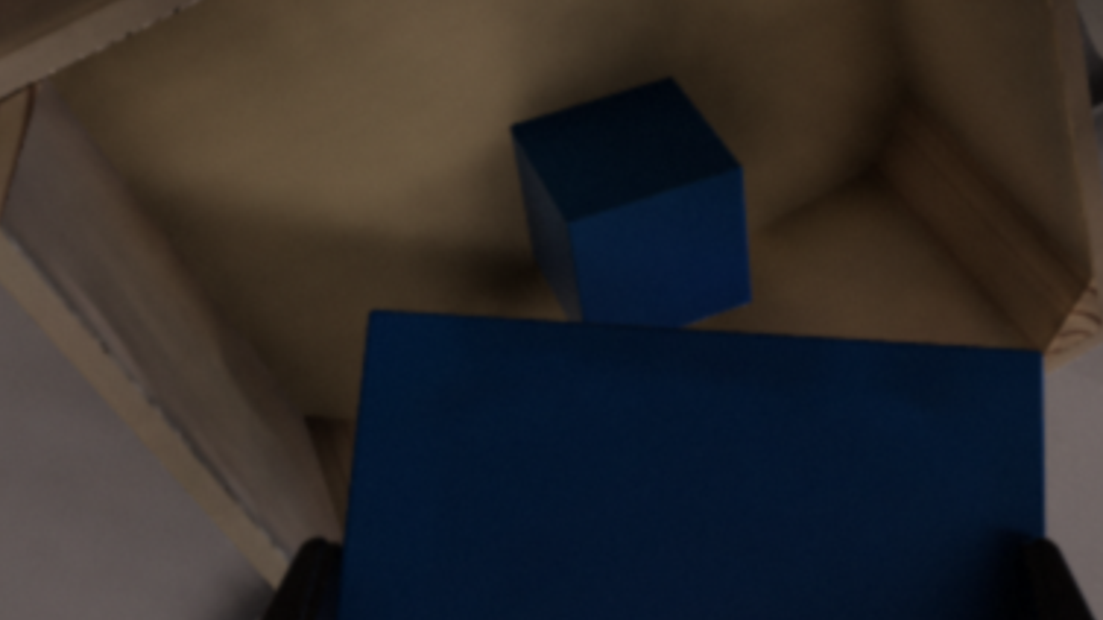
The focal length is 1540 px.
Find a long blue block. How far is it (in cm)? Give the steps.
Pixel: (870, 489)
Endpoints: (348, 485), (1044, 527)
Apparent span = sqrt((1044 - 348)**2 + (527 - 485)**2) = 697 px
Physical span ~ 5.8 cm
Depth = focal length * physical span / apparent span = 1540 * 5.8 / 697 = 12.8 cm
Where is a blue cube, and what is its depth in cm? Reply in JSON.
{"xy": [633, 200], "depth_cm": 23.2}
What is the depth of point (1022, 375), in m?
0.134
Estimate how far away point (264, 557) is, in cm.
20.2
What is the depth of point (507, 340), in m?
0.131
